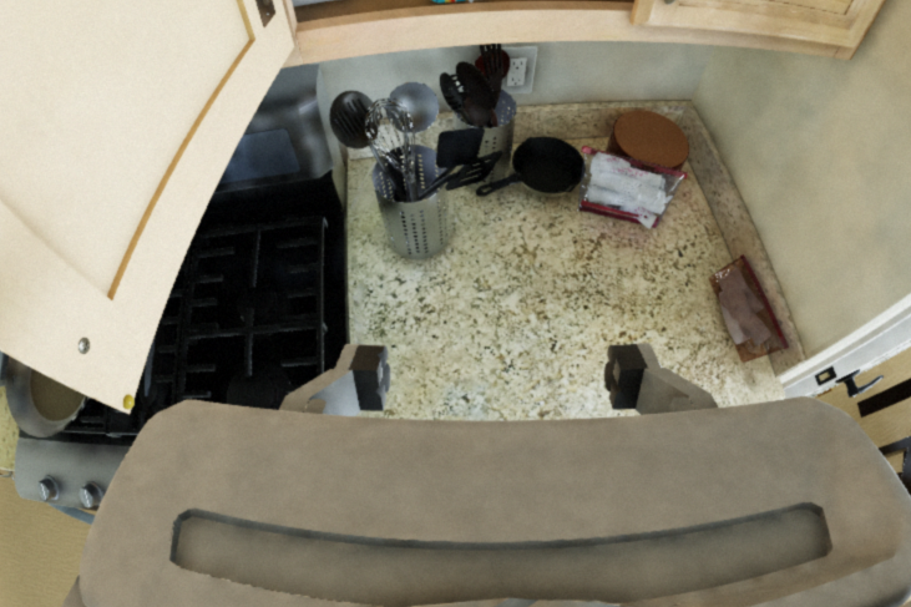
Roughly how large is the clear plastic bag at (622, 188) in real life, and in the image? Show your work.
Actual span ≈ 18.0 cm
Opposite edges: (580, 178), (670, 201)
Apparent span = √((670 − 580)² + (201 − 178)²) = 93 px
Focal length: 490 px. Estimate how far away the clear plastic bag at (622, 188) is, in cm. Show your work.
Distance from the camera = focal length × actual span / apparent span = 490 × 18.0 / 93 = 94.8 cm
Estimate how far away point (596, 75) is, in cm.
92.3
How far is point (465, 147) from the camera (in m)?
0.684
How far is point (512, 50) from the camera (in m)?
0.837
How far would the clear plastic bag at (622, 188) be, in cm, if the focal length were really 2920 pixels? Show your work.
Distance from the camera = focal length × actual span / apparent span = 2920 × 18.0 / 93 = 565.2 cm
